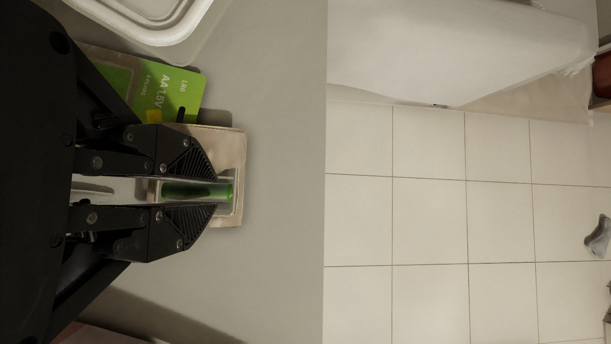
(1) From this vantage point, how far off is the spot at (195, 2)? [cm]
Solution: 16.4
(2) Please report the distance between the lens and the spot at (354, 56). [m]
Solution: 1.036
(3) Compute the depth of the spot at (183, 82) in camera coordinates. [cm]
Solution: 20.8
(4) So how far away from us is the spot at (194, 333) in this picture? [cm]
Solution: 20.2
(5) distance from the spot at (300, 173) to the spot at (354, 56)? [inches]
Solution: 37.2
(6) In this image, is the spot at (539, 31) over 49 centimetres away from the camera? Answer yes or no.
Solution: Yes.
